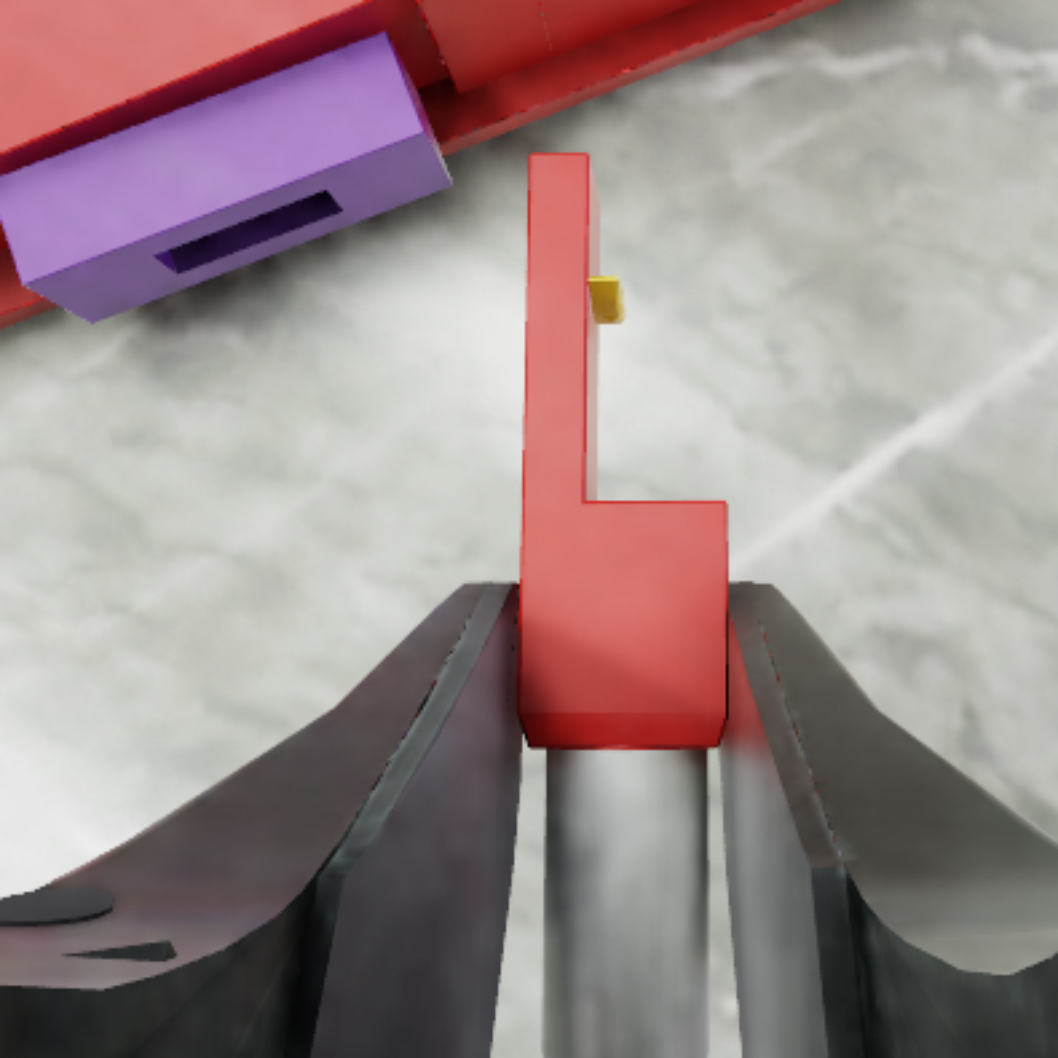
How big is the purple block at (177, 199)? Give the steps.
Physical size ≈ 5.5 cm
Opposite edges: (13, 262), (422, 108)
Size in the image = √((422 - 13)² + (262 - 108)²) = 437 px
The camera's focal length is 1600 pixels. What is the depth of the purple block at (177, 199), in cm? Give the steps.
Distance = focal length × physical size / size in the image = 1600 × 5.5 / 437 = 20.1 cm
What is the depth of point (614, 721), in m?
0.136
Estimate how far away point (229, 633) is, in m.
0.223
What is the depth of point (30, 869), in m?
0.217
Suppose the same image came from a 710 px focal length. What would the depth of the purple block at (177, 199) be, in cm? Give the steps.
Distance = focal length × physical size / size in the image = 710 × 5.5 / 437 = 8.9 cm
